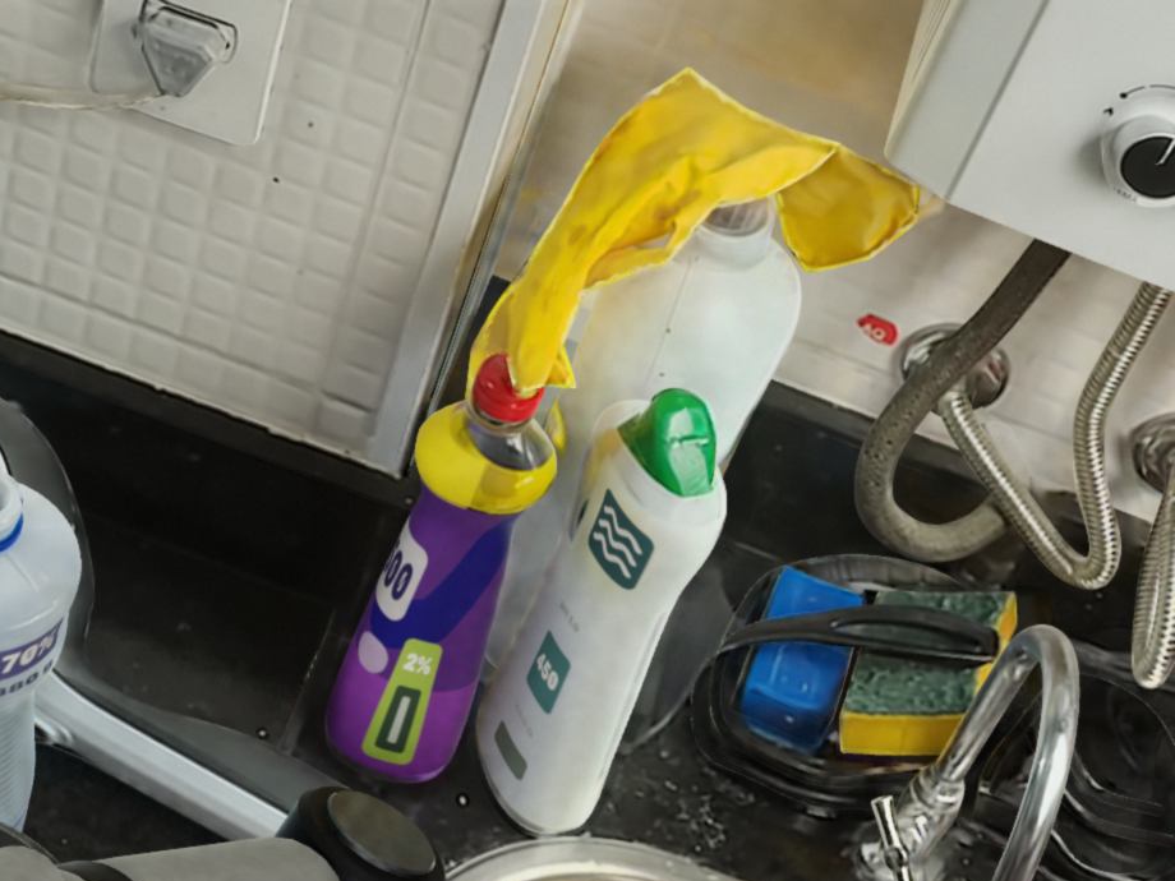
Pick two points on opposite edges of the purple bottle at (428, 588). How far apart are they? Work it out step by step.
True size ≈ 5.5 cm
Opposite edges: (382, 573), (495, 611)
Size in pixels = √((495 − 382)² + (611 − 573)²) = 119 px
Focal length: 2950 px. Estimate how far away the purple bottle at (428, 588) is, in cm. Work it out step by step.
Distance = focal length × true size ÷ size in pixels = 2950 × 5.5 ÷ 119 = 136.3 cm
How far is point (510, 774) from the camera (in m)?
1.424
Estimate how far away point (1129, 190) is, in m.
1.213
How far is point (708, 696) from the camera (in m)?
1.512
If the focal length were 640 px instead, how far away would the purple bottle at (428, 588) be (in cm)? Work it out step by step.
Distance = focal length × true size ÷ size in pixels = 640 × 5.5 ÷ 119 = 29.6 cm
